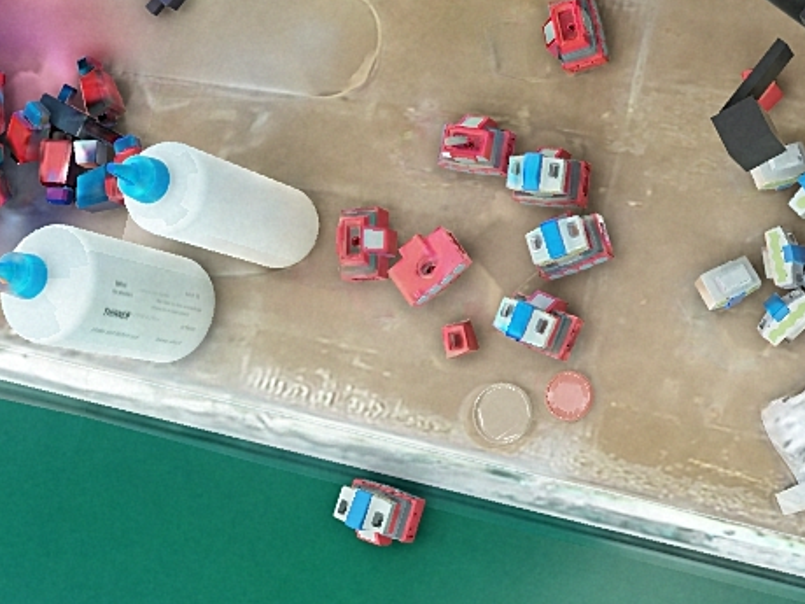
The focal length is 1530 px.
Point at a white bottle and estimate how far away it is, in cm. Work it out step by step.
Position in the image: (93, 275)
Endpoints: (94, 351), (124, 241)
Apparent span = √((124 − 94)² + (351 − 241)²) = 114 px
Physical span ≈ 7.4 cm
Distance = focal length × physical span / apparent span = 1530 × 7.4 / 114 = 99.3 cm
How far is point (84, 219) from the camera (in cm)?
113.7
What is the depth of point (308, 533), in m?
1.051
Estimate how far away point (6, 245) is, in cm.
115.6
